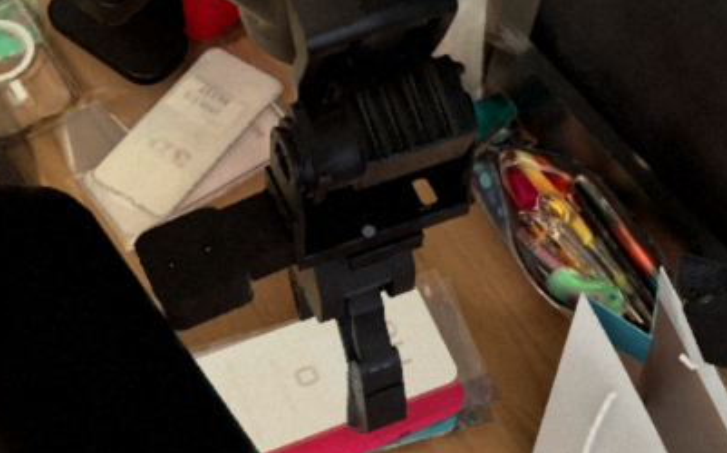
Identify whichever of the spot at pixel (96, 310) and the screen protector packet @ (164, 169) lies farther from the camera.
The screen protector packet @ (164, 169)

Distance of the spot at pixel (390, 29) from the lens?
846 millimetres

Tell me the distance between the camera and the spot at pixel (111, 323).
510 millimetres

